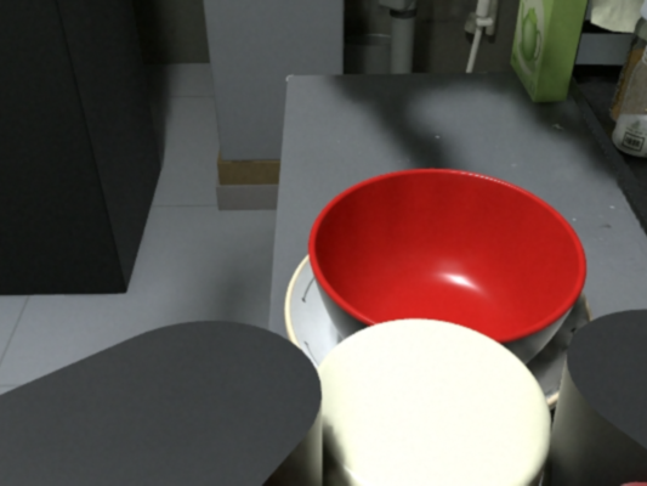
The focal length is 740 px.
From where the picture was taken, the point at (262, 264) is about 1.790m away.
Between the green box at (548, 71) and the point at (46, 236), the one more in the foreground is the green box at (548, 71).
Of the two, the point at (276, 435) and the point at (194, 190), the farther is the point at (194, 190).
